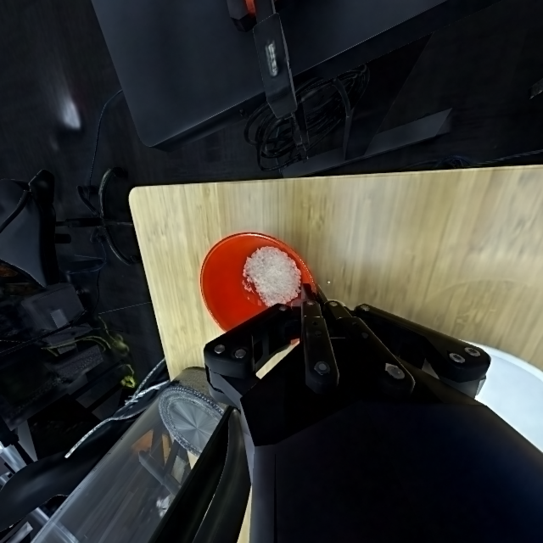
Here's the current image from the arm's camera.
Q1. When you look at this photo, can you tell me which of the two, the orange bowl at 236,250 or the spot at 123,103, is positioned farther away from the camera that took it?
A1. the spot at 123,103

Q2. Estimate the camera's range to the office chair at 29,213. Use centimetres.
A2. 83.0 centimetres

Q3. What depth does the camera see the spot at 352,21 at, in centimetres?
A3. 13.1 centimetres

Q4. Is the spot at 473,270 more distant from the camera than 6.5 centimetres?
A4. yes

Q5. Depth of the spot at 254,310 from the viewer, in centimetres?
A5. 21.2 centimetres

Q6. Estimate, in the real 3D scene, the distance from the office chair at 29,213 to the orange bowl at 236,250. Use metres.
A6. 1.249 metres

